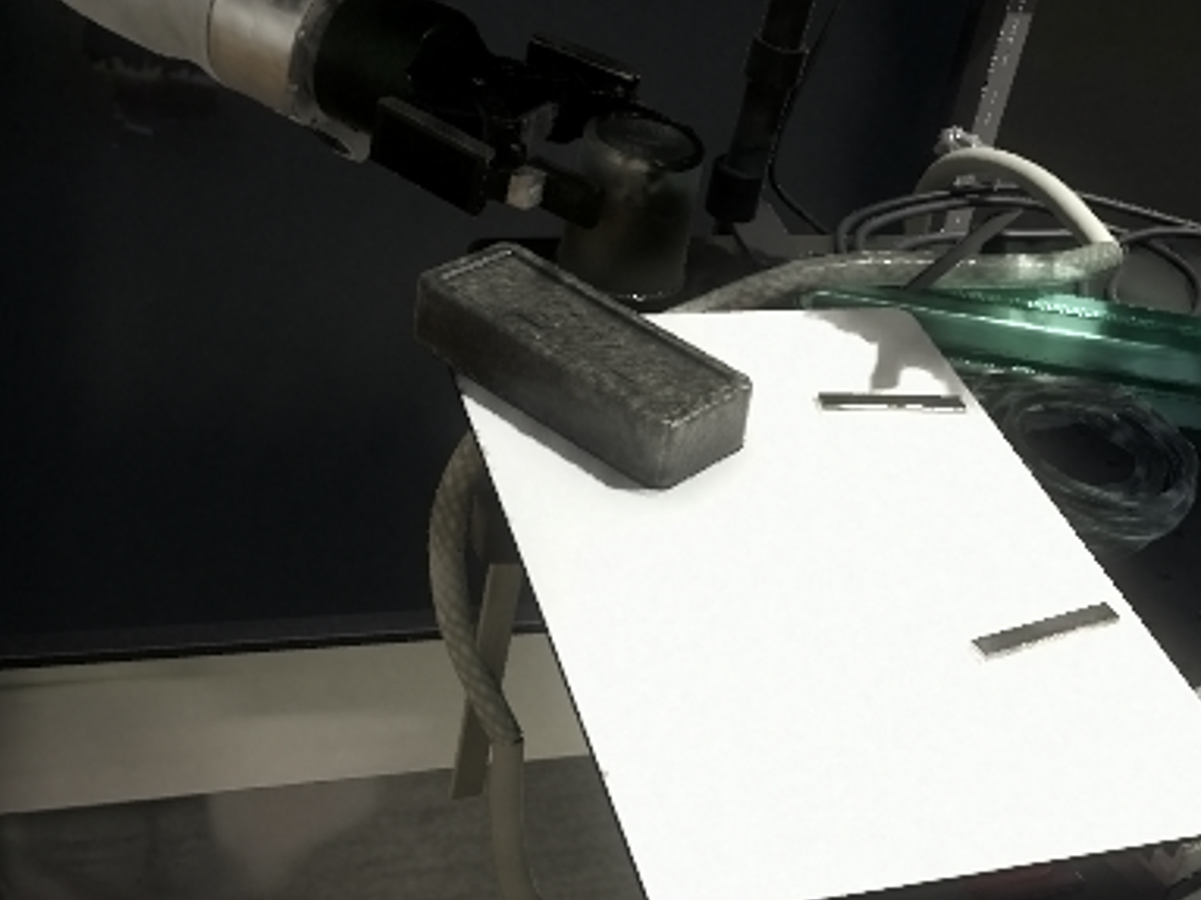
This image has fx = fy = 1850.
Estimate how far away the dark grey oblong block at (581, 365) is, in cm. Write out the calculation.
True size ≈ 13.4 cm
Edge pixels: (420, 273), (735, 454)
Apparent size = √((735 - 420)² + (454 - 273)²) = 363 px
Depth = focal length × true size / apparent size = 1850 × 13.4 / 363 = 68.3 cm
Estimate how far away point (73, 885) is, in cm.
161.4
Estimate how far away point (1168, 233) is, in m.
1.04
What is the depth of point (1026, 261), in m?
0.82
